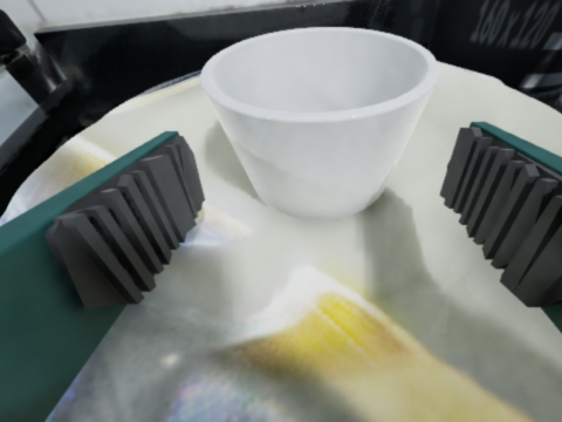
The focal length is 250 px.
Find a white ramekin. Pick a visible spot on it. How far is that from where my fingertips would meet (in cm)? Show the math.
Where the fingertips would meet: at (321, 165), depth ≈ 7.8 cm
White ramekin: at (333, 86), depth ≈ 12.6 cm
Ahead = object depth − fingertip depth = 12.6 − 7.8 = 4.8 cm
Right of the fingertips ≈ 0.8 cm
Down from the fingertips ≈ -4.9 cm
Total distance = √(ahead² + right² + down²) = √(4.8² + 0.8² + (-4.9)²) = 6.9 cm
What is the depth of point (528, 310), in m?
0.066
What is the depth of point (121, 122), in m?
0.131
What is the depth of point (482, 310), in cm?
6.8
